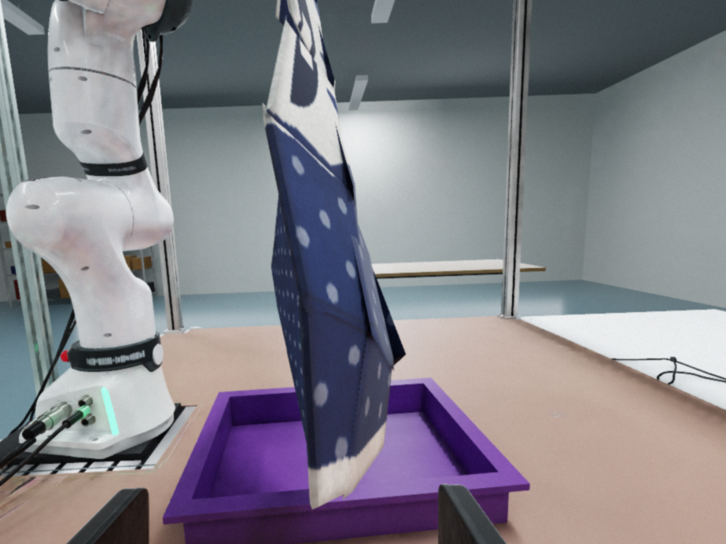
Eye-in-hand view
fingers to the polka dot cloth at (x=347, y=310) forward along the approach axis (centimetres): 6
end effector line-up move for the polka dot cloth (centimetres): 2 to the right, 5 up
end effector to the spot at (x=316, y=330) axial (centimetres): 4
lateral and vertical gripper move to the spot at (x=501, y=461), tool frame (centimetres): 21 to the right, 14 down
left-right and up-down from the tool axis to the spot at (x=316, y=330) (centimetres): 0 to the right, 4 up
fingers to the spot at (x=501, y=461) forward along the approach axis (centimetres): 33
